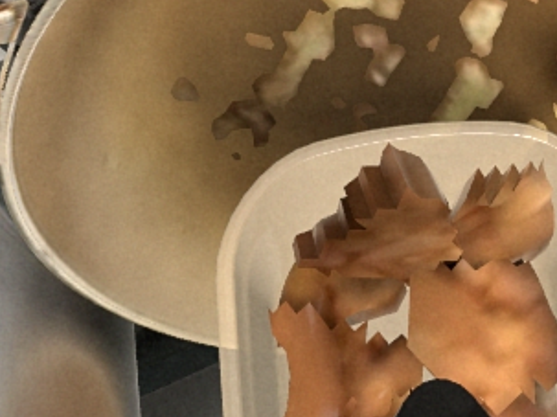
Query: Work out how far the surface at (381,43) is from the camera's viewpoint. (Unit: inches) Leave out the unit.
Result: 16.7
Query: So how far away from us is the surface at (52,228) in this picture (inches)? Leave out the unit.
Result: 15.9
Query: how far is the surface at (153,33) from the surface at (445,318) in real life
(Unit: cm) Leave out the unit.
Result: 16.4
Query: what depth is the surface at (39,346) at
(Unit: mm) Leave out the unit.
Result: 421
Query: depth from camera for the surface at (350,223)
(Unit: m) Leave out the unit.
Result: 0.336
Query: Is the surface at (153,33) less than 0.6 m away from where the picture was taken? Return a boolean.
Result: True
